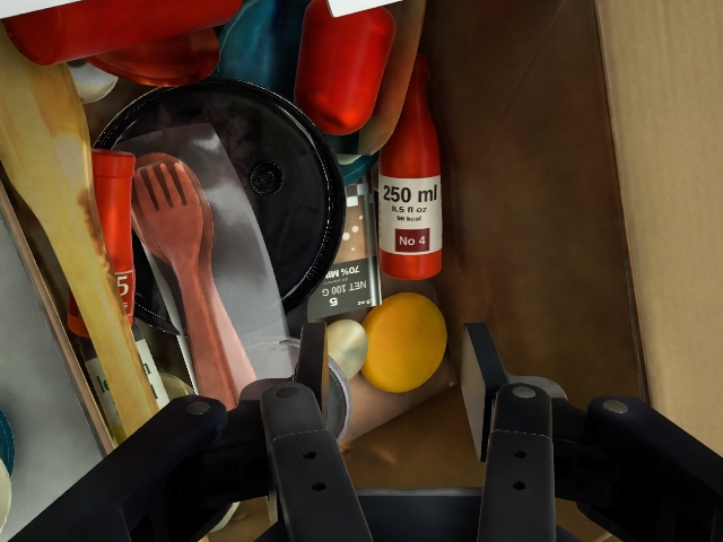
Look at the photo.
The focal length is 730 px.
What distance separates the yellow round toy seen at x=392, y=335 from the camera in m?
=> It's roughly 0.414 meters from the lens.
Is point x=227, y=499 or point x=363, y=122 the nearer one?
=> Point x=227, y=499, by the look of it.
Point x=494, y=535 — depth in m?
=> 0.111 meters from the camera.
